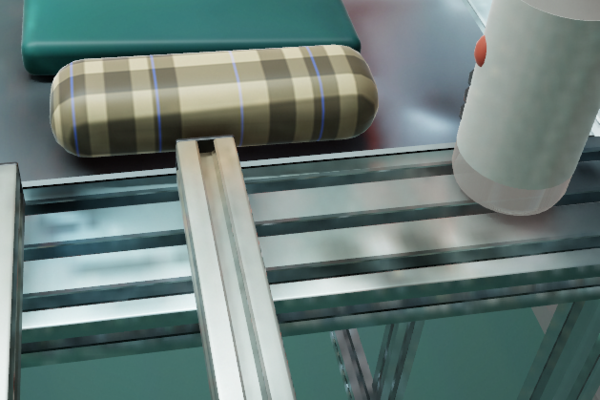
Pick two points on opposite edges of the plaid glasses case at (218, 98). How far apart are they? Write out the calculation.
Physical span ≈ 16.9 cm
Opposite edges: (49, 110), (376, 87)
Apparent span = √((376 − 49)² + (110 − 87)²) = 328 px
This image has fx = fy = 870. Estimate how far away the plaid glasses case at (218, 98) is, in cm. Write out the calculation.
Distance from the camera = focal length × physical span ÷ apparent span = 870 × 16.9 ÷ 328 = 44.8 cm
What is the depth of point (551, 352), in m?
0.549
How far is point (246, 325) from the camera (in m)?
0.368
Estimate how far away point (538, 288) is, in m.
0.441
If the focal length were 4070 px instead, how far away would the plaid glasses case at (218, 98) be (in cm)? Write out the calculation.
Distance from the camera = focal length × physical span ÷ apparent span = 4070 × 16.9 ÷ 328 = 209.7 cm
